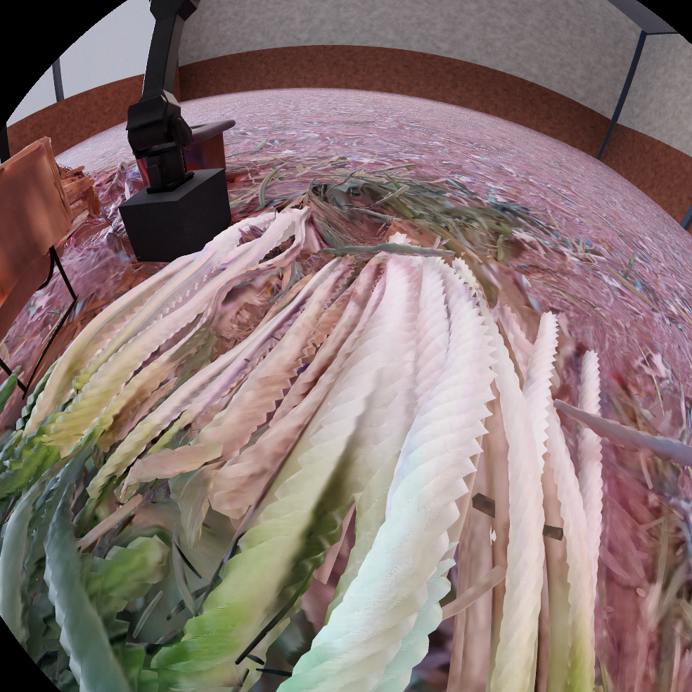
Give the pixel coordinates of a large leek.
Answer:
[343,650]

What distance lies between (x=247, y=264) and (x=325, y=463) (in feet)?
1.046

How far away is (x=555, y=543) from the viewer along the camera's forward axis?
0.175 metres

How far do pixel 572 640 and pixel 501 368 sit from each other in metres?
0.232

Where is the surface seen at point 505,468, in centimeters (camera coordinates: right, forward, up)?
(10.9, 18.3, -8.4)

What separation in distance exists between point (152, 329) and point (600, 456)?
516 mm

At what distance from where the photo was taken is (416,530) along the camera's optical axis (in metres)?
0.095

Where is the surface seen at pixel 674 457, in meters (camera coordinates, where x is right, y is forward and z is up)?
(0.304, 0.158, -0.097)

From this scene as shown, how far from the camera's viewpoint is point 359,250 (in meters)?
0.382

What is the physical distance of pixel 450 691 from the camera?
12.0 cm

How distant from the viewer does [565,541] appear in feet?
0.557

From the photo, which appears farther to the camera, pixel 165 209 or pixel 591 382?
pixel 165 209

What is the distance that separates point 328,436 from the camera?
0.180 metres

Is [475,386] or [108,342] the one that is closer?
[475,386]

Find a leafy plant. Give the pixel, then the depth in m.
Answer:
(108, 575), 0.098 m

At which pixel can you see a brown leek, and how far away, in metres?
[234, 484], 0.158 metres

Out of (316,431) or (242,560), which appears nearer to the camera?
(242,560)

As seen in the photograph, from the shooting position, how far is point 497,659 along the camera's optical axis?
0.281 feet

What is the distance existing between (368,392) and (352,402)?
0.048ft

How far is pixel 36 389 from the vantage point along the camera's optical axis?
23.1 cm
